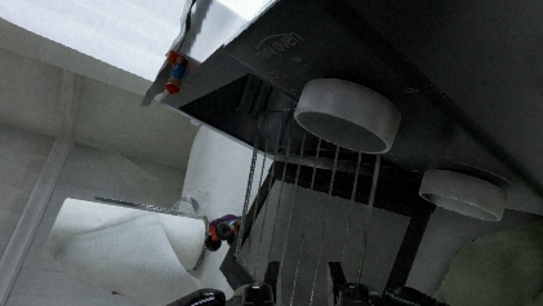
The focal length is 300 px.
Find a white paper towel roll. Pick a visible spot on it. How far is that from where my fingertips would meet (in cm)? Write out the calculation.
Where the fingertips would meet: pixel (304, 282), depth ~ 17.0 cm
White paper towel roll: pixel (118, 234), depth ~ 57.5 cm
Ahead = object depth - fingertip depth = 57.5 - 17.0 = 40.5 cm
Right of the fingertips ~ -34.4 cm
Down from the fingertips ~ 9.3 cm
Total distance = sqrt(ahead**2 + right**2 + down**2) = sqrt(40.5**2 + (-34.4)**2 + 9.3**2) = 53.9 cm
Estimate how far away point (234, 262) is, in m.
0.40
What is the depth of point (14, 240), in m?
1.08
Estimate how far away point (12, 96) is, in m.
1.08
